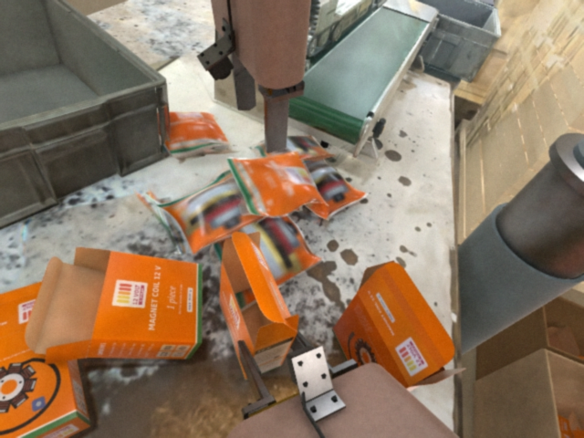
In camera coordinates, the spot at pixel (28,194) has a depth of 47cm.
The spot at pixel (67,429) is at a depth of 32cm.
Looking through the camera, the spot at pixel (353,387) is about 27cm away.
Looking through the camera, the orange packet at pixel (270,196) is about 50cm away.
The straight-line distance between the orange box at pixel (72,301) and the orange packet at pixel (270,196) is 28cm.
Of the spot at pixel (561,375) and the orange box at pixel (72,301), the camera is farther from the spot at pixel (561,375).
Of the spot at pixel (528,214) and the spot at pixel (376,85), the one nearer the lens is the spot at pixel (528,214).
